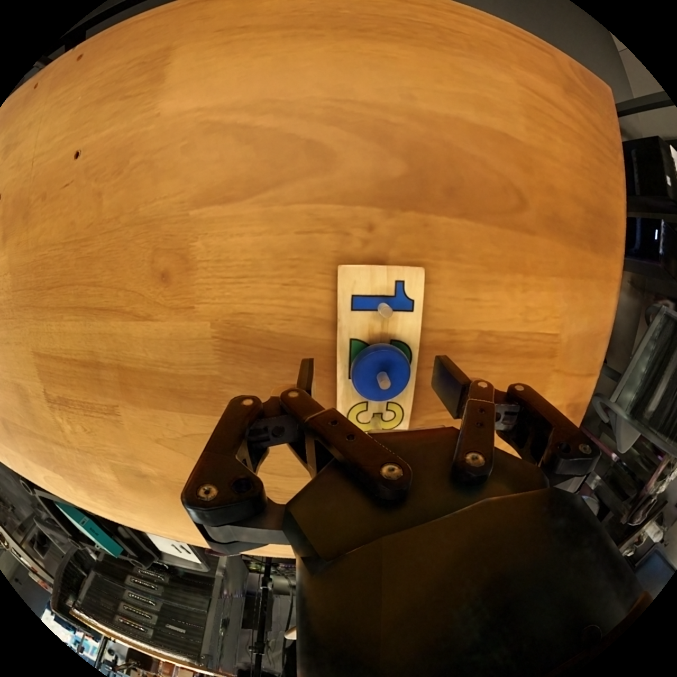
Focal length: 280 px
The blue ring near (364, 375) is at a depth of 172 mm.
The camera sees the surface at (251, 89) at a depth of 129 mm.
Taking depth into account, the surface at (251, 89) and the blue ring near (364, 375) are 206 mm apart.
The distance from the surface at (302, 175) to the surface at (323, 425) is 144 mm.
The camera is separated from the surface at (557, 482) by 68 mm.
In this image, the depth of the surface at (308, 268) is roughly 172 mm.
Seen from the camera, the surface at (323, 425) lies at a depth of 89 mm.
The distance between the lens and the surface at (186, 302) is 173 mm.
